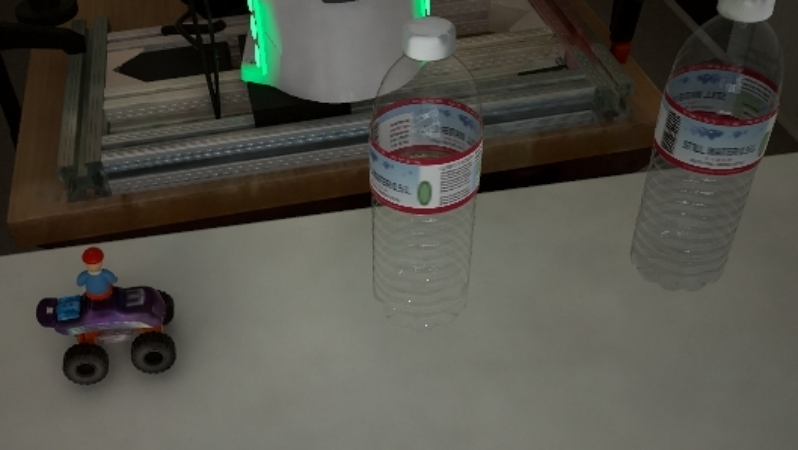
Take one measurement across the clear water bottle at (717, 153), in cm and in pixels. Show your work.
True size ≈ 6.1 cm
Endpoints: (653, 139), (759, 163)
Size in pixels = √((759 - 653)² + (163 - 139)²) = 109 px
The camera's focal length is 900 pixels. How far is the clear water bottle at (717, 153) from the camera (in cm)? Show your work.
Distance from the camera = focal length × true size / size in pixels = 900 × 6.1 / 109 = 50.4 cm
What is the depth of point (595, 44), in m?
0.858
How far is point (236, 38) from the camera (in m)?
0.914
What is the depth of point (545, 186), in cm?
68.8
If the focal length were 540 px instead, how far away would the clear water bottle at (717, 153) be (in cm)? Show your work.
Distance from the camera = focal length × true size / size in pixels = 540 × 6.1 / 109 = 30.2 cm
